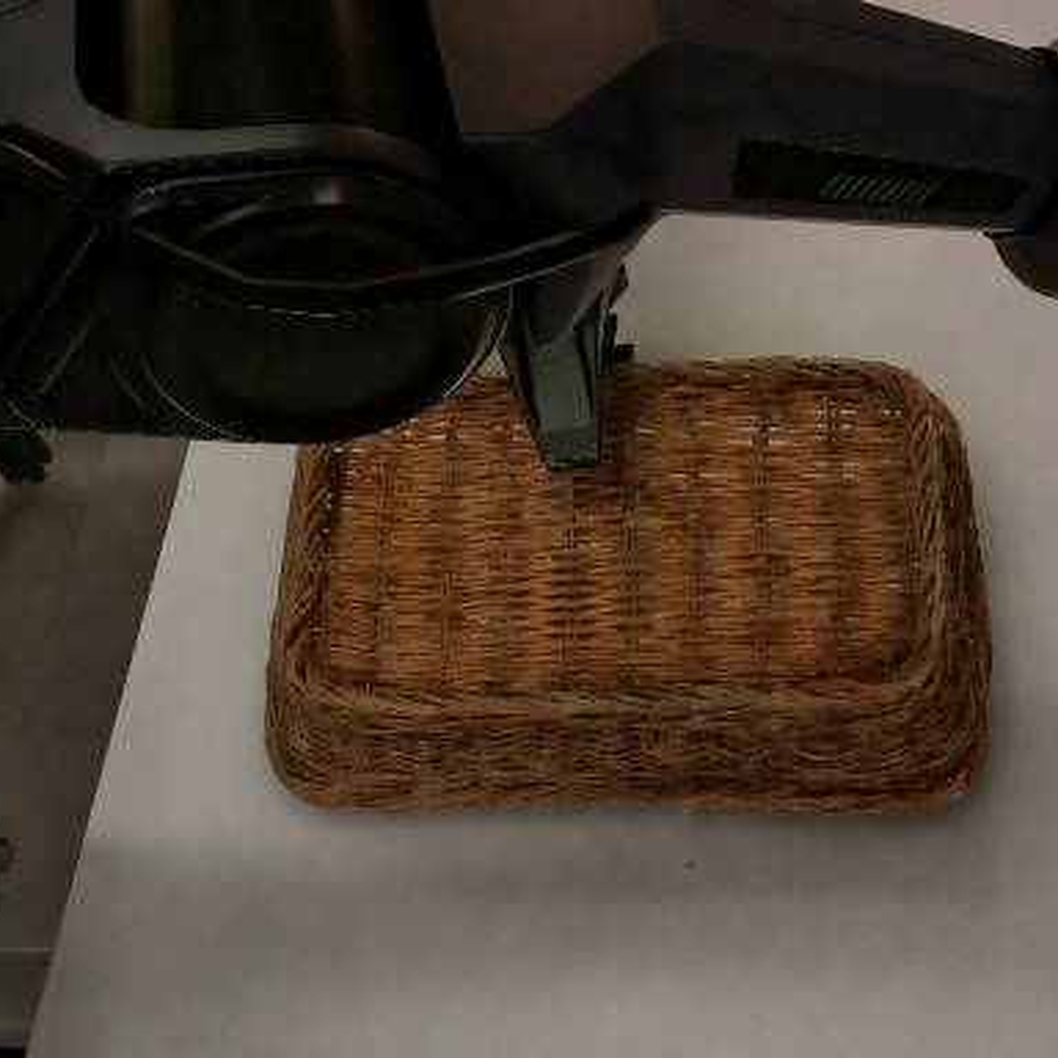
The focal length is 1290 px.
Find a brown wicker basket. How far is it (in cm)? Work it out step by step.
Location: (943, 618)
Edge pixels: (278, 585), (985, 585)
Size in pixels = 985 - 278 = 707 px
Actual size ≈ 28.1 cm
Depth = focal length · actual size / size in pixels = 1290 · 28.1 / 707 = 51.3 cm
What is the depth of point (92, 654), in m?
0.91
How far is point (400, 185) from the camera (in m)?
0.18
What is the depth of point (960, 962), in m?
0.47
